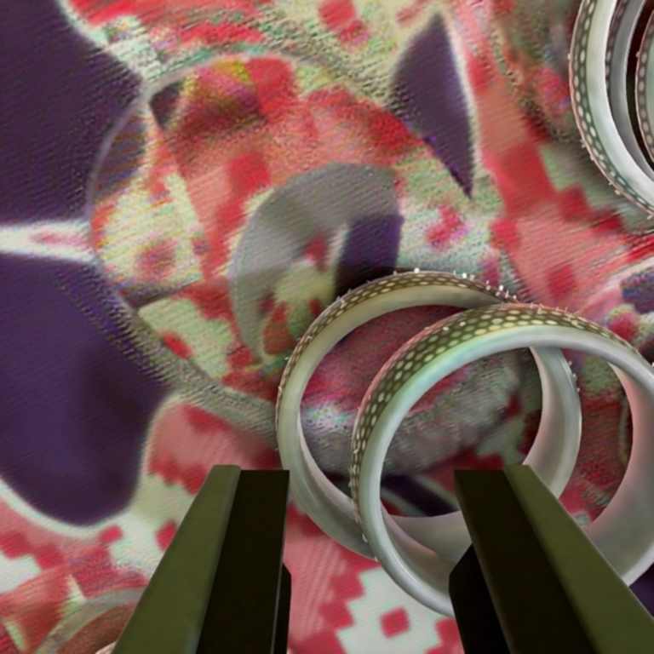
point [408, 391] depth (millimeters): 142
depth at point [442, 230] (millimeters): 172
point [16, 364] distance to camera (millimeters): 178
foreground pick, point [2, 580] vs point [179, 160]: point [179, 160]
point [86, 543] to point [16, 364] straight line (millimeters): 48
